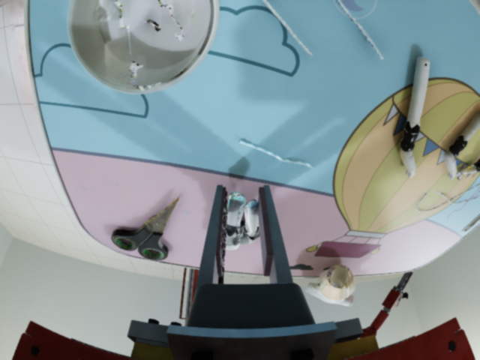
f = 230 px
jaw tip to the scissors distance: 9.8cm
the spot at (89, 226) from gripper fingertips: 17.7cm
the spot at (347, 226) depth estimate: 20.2cm
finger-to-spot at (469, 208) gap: 32.2cm
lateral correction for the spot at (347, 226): right
